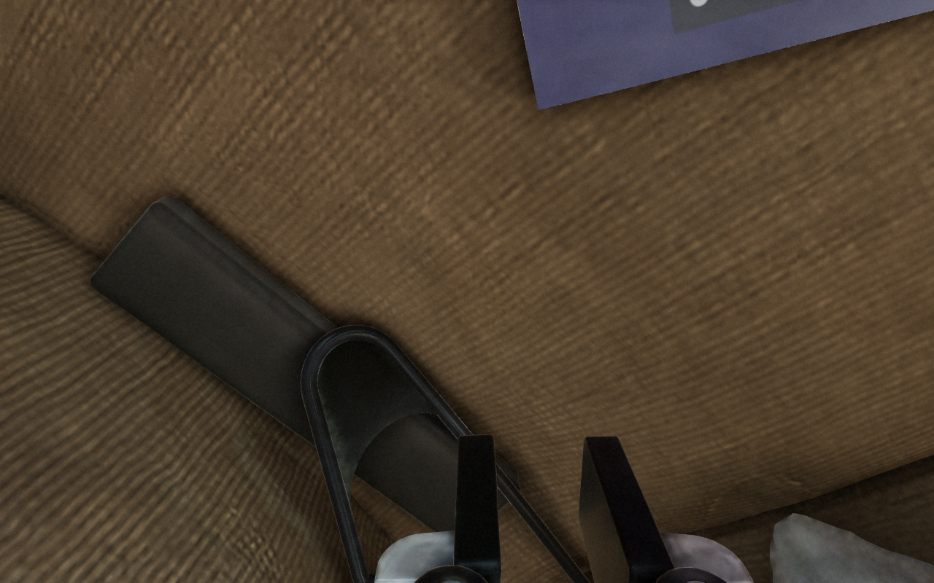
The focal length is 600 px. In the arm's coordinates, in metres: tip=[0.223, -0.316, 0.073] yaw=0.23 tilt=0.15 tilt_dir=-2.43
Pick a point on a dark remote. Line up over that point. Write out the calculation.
Dark remote: pixel (232, 292)
Going straight down, the gripper lands at: (545, 287)
Error right in the picture: about -0.120 m
Error up in the picture: about -0.008 m
Picture right, in the arm's axes = (cos(yaw), sin(yaw)) = (cos(0.23), sin(0.23)) = (0.974, 0.228)
Picture up, in the arm's axes = (-sin(yaw), cos(yaw)) = (-0.228, 0.974)
Move = error right * picture right + error up * picture up = -0.120 * (0.974, 0.228) + (-0.008) * (-0.228, 0.974) = (-0.115, -0.035) m
New position = tip + move = (0.223, -0.316) + (-0.115, -0.035) = (0.108, -0.351) m
Distance to move = sqrt((-0.115)^2 + (-0.035)^2) = 0.120 m
Lined up to begin with (within 0.02 m)? 0.120 >= 0.02, so no
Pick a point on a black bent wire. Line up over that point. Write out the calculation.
Black bent wire: pixel (334, 390)
Going straight down, the gripper lands at: (545, 287)
Error right in the picture: about -0.081 m
Error up in the picture: about -0.046 m
Picture right, in the arm's axes = (cos(yaw), sin(yaw)) = (cos(0.23), sin(0.23)) = (0.974, 0.228)
Picture up, in the arm's axes = (-sin(yaw), cos(yaw)) = (-0.228, 0.974)
Move = error right * picture right + error up * picture up = -0.081 * (0.974, 0.228) + (-0.046) * (-0.228, 0.974) = (-0.068, -0.063) m
New position = tip + move = (0.223, -0.316) + (-0.068, -0.063) = (0.155, -0.379) m
Distance to move = sqrt((-0.068)^2 + (-0.063)^2) = 0.093 m
Lined up to begin with (within 0.02 m)? 0.093 >= 0.02, so no
